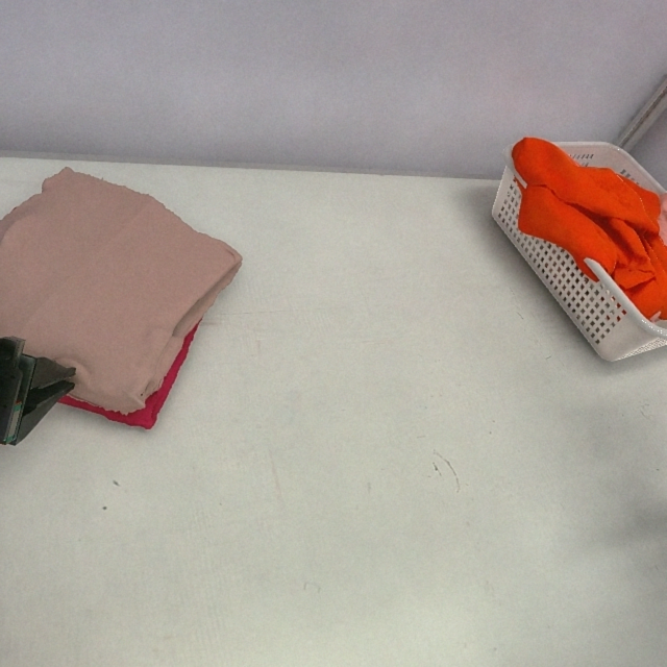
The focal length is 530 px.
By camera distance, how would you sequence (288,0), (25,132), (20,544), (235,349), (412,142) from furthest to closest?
(412,142)
(25,132)
(288,0)
(235,349)
(20,544)

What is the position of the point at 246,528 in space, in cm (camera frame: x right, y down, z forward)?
(-7.6, 17.0, 45.8)

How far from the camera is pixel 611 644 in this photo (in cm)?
48.4

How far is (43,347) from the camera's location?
0.429m

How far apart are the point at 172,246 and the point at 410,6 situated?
1.373 ft

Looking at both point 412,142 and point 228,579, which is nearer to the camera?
point 228,579

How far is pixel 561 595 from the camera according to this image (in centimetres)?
49.9

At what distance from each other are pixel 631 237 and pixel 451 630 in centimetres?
52.1

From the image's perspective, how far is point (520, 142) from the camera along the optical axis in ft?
2.391

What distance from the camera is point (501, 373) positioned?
64.5 cm

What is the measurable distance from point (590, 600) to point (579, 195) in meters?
0.476

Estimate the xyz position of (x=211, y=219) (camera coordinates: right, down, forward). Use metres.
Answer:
(-0.155, -0.145, 0.668)

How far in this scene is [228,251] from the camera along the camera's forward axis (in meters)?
0.577

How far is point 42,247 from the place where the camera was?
0.473 meters

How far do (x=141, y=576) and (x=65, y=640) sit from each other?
0.062m

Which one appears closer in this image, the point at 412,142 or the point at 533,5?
the point at 533,5

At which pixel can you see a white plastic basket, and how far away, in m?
(637, 334), 0.632 m

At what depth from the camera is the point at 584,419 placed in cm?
63.7
